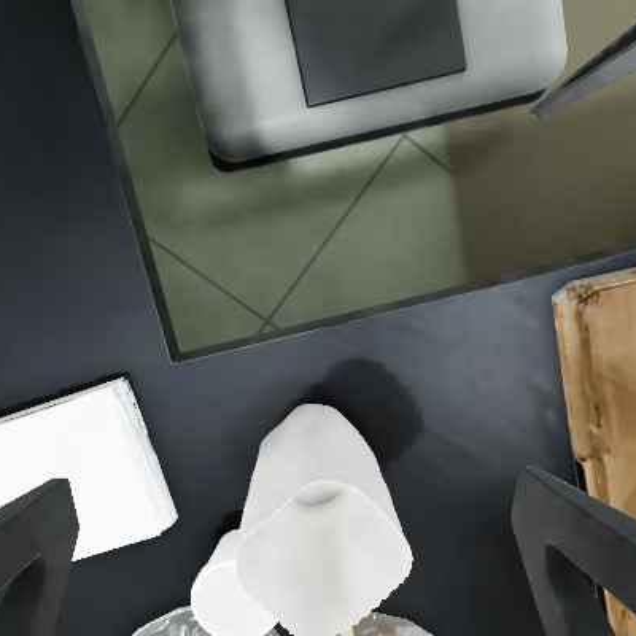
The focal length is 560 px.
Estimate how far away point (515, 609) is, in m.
0.37
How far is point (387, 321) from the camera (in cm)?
32.9
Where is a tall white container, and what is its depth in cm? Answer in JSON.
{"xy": [312, 506], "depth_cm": 35.1}
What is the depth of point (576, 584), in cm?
9.7
